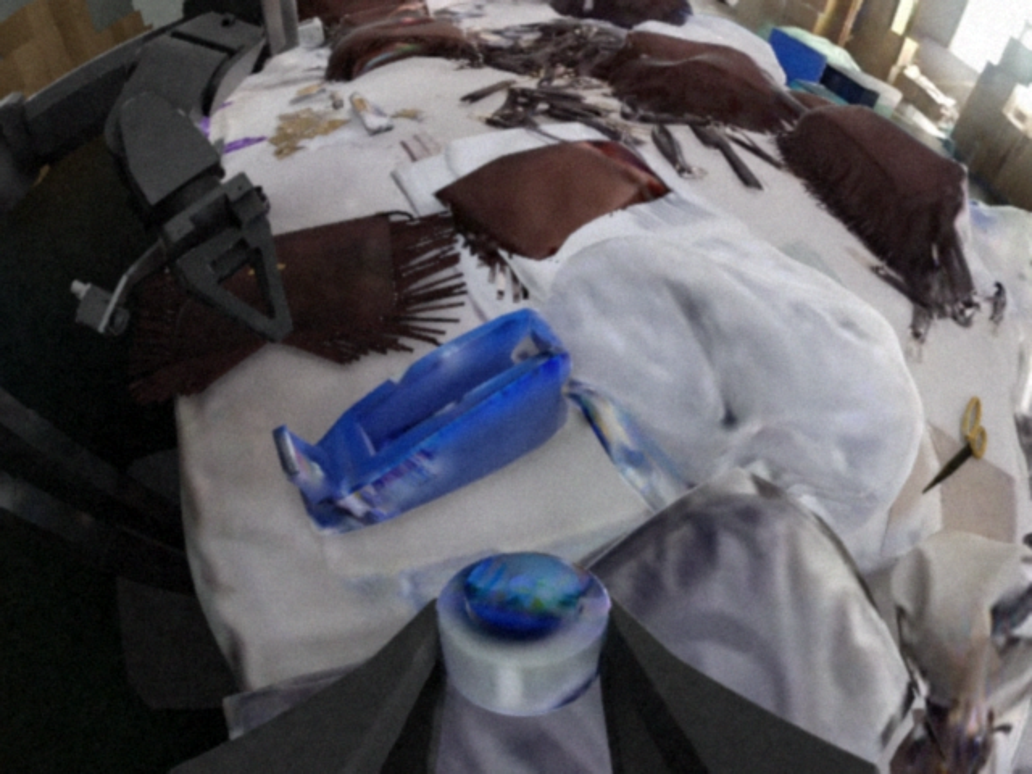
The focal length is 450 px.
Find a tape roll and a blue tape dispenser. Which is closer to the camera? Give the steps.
Tape roll: pixel (489, 634), depth ≈ 8.2 cm
Blue tape dispenser: pixel (403, 453), depth ≈ 28.8 cm
Depths: 8.2 < 28.8
Closer to the camera: tape roll
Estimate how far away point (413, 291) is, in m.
0.44
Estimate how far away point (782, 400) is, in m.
0.27
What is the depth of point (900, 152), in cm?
49.5
